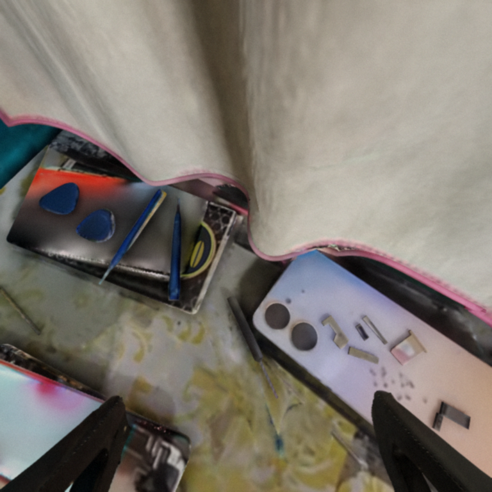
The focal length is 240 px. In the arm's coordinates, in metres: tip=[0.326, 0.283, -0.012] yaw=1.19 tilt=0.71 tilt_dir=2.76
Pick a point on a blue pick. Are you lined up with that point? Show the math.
Blue pick: at (91, 227)
Spot straight below the gripper: (250, 370)
Error right in the picture ≈ -0.130 m
Error up in the picture ≈ 0.112 m
Picture right, in the arm's axes = (cos(yaw), sin(yaw)) = (cos(1.19), sin(1.19)) = (0.372, 0.928)
Picture up, in the arm's axes = (-sin(yaw), cos(yaw)) = (-0.928, 0.372)
Move = error right × picture right + error up × picture up = -0.130 × (0.372, 0.928) + 0.112 × (-0.928, 0.372) = (-0.152, -0.079) m
New position = tip + move = (0.326, 0.283) + (-0.152, -0.079) = (0.174, 0.204) m
Length of the move = √((-0.152)² + (-0.079)²) = 0.171 m
Lined up (within 0.02 m)? 0.171 ≥ 0.02, so no
